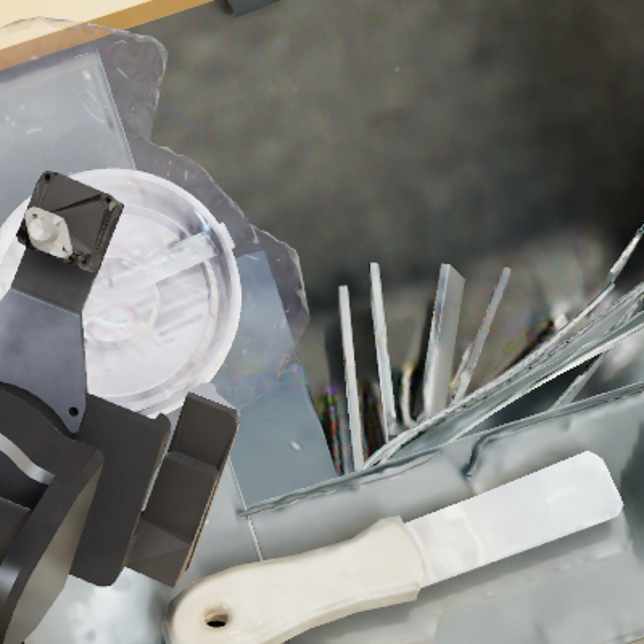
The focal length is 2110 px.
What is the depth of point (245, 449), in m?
1.086
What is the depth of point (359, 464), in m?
1.109
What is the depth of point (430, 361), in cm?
111.6
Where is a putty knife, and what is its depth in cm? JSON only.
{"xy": [305, 578], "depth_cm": 81.0}
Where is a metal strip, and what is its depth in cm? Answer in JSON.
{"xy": [448, 276], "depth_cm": 112.9}
